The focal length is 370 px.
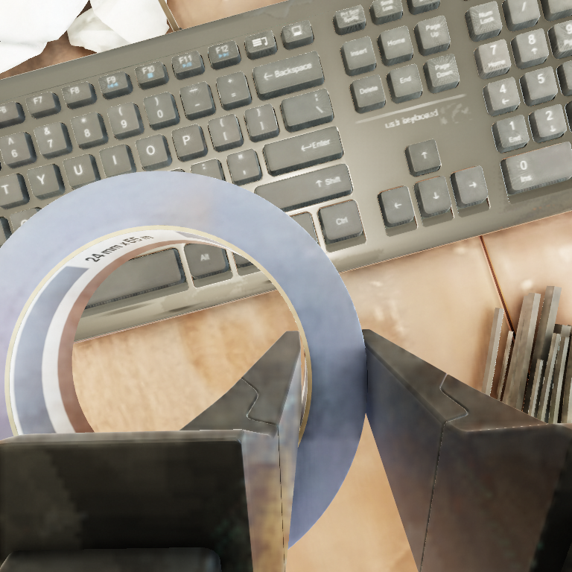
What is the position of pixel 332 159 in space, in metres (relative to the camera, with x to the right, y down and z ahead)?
(0.024, -0.065, 0.188)

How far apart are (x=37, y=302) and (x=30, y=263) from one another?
0.010 m

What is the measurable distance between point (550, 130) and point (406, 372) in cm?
17.8

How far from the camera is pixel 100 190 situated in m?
0.095

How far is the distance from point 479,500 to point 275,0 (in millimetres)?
251

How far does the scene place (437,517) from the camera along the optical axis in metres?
0.062

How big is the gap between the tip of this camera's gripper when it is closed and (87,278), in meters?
0.075

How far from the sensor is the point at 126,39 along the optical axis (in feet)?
0.656

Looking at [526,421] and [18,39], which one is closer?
[526,421]

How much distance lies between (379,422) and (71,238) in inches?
3.56

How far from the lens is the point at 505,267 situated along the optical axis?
0.657 feet

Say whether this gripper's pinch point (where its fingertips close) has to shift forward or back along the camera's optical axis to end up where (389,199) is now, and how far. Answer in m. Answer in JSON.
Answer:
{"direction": "forward", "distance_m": 0.074}

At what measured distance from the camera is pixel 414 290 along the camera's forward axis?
0.658 ft

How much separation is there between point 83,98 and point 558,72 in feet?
0.783

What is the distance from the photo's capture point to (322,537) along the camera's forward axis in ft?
0.644

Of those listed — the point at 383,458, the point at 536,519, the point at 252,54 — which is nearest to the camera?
the point at 536,519

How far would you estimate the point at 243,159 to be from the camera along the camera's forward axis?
0.184 meters

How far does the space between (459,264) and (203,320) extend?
0.144m

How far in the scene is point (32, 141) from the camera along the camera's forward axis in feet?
0.617

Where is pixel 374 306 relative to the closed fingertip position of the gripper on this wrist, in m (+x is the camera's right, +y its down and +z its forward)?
(0.038, -0.007, 0.090)

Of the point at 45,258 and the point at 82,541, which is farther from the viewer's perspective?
the point at 45,258

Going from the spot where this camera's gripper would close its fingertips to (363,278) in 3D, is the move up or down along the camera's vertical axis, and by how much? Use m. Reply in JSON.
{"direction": "up", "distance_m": 0.022}

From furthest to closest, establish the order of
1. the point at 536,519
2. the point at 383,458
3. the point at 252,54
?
the point at 252,54 → the point at 383,458 → the point at 536,519

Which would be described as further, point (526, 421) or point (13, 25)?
point (13, 25)

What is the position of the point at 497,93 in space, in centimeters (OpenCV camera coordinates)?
(10.5, -9.6, 18.2)

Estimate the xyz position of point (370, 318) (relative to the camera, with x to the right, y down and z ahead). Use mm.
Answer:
(46, 18, 200)

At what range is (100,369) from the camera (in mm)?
202
